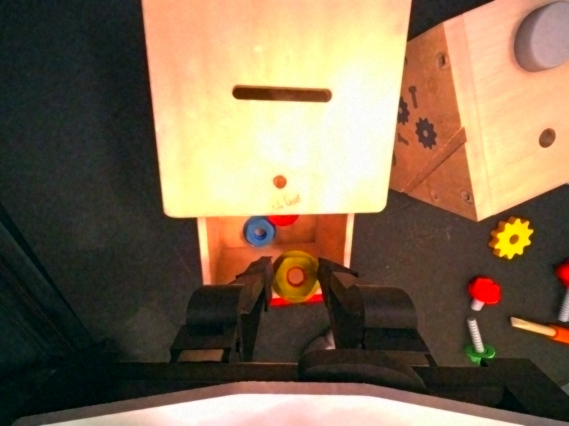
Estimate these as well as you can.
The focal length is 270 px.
Any idea how far the blue flanged nut at x=250, y=230 is from the spot at pixel x=380, y=71?
(A) 39 millimeters
(B) 175 millimeters
(C) 106 millimeters
(D) 65 millimeters

B

What depth would a depth sensor at the camera report for the orange screwdriver at x=533, y=326?
(A) 193 millimeters
(B) 384 millimeters

B

what is distance of the toy gear at x=502, y=232 to the camera
(A) 150 millimeters
(B) 100 millimeters
(C) 226 millimeters
(D) 339 millimeters

D

Please report the distance between the lens and the yellow flanged nut at x=284, y=269.
(A) 176 millimeters
(B) 339 millimeters
(C) 1250 millimeters
(D) 651 millimeters

A

Camera-wise, the blue flanged nut at x=250, y=230 or the spot at pixel x=417, y=287, which is closer?
(A) the spot at pixel x=417, y=287
(B) the blue flanged nut at x=250, y=230

B

Could you estimate how far the spot at pixel x=341, y=397 is from the camera?
(A) 62 millimeters
(B) 30 millimeters

A

Which one is more in the foreground, the spot at pixel x=376, y=319 or the green bolt at x=480, y=349?
(A) the green bolt at x=480, y=349
(B) the spot at pixel x=376, y=319

B

what depth is the spot at pixel x=333, y=49 at
(A) 244 millimeters
(B) 161 millimeters
(C) 369 millimeters
(D) 106 millimeters

B

